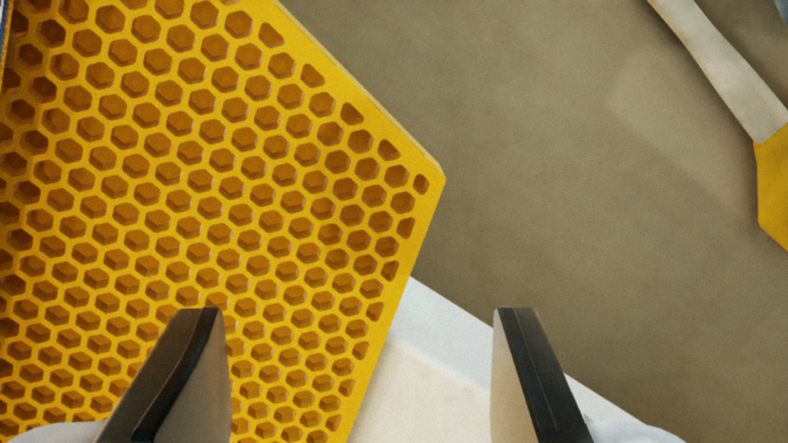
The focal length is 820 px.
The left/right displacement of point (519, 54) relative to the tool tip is 6.0 centimeters to the right.
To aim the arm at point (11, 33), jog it 6.1 centimeters to the left and 4.6 centimeters up.
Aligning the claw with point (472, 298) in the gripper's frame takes 4.4 centimeters to the right and 10.8 centimeters down.
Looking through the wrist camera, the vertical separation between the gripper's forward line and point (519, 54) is 1.5 centimeters up.
